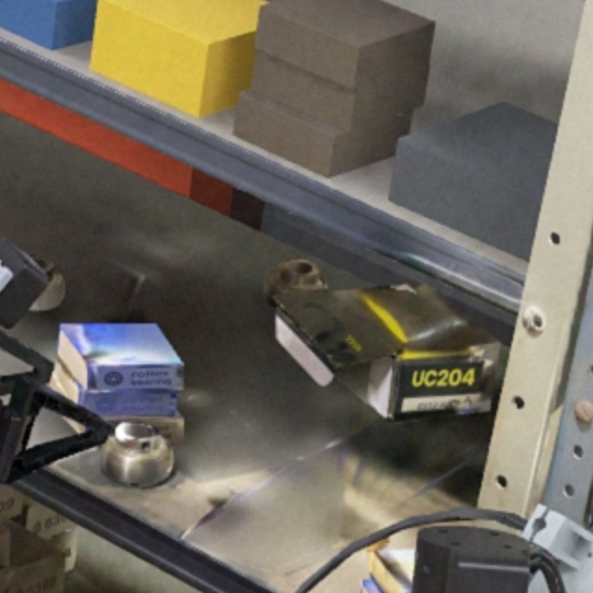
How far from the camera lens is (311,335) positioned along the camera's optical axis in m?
2.344

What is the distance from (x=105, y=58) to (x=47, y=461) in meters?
0.254

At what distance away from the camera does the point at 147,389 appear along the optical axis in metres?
2.250

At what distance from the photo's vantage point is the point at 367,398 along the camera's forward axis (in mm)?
2369

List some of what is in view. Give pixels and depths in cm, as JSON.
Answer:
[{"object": "roller bearing box", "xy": [84, 348], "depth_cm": 225.1}]

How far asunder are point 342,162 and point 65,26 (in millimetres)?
231

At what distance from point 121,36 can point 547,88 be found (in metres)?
0.295

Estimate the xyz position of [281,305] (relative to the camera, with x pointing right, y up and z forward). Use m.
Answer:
(-0.010, -0.006, 2.374)

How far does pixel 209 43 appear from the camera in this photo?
6.782 feet

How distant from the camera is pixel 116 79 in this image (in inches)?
83.56

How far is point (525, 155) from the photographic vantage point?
199.8 centimetres

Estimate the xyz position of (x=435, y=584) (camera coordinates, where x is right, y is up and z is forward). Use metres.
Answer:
(0.068, -0.141, 1.662)

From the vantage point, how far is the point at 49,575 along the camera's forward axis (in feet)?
8.229

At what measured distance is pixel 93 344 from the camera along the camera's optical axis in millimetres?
2258
